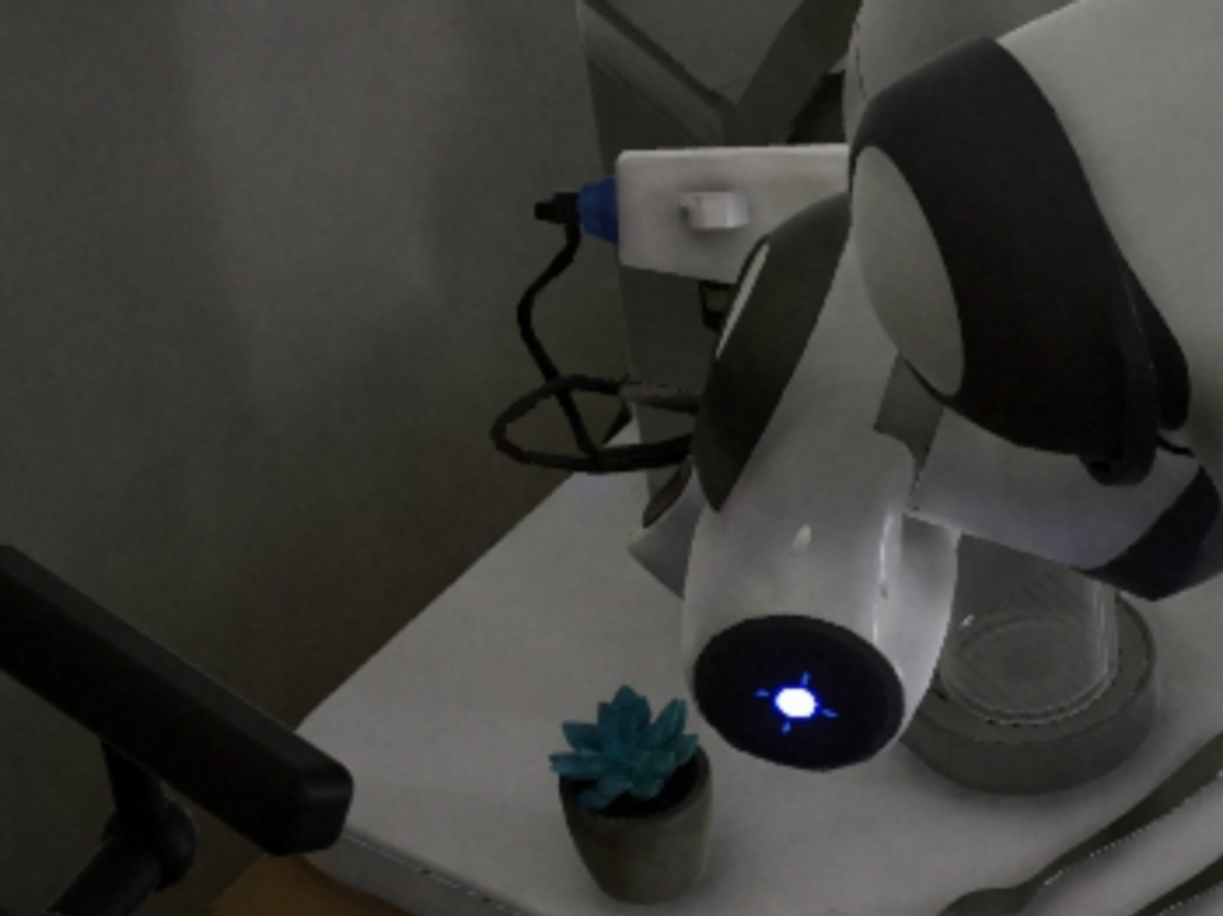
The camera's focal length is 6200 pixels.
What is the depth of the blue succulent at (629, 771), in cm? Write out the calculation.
Actual span ≈ 8.4 cm
Edges: (602, 703), (678, 894)
Span in the image = sqrt((678 - 602)^2 + (894 - 703)^2) = 206 px
Depth = focal length * actual span / span in the image = 6200 * 8.4 / 206 = 252.8 cm
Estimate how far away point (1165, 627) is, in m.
2.594
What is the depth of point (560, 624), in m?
2.631
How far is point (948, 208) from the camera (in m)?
1.556
